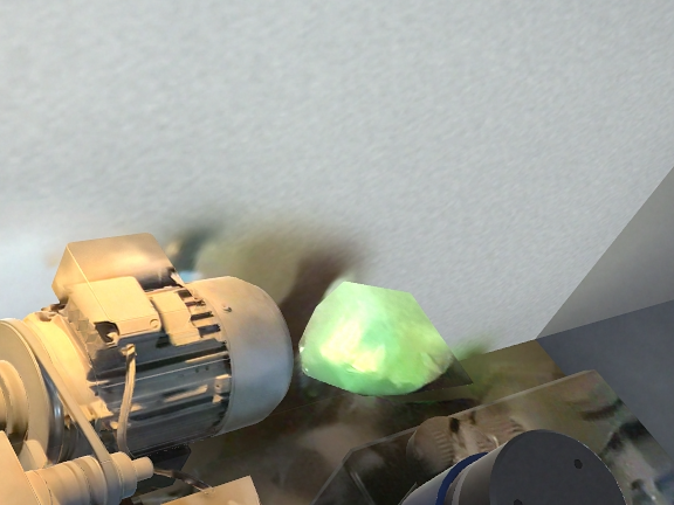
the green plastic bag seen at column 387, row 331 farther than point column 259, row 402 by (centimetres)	46.9
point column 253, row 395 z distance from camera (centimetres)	120.5
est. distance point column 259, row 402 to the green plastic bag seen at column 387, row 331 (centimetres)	50.1
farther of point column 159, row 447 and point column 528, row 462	point column 159, row 447
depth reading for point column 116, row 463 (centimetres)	98.4
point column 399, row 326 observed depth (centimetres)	171.0
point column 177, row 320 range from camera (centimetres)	113.7
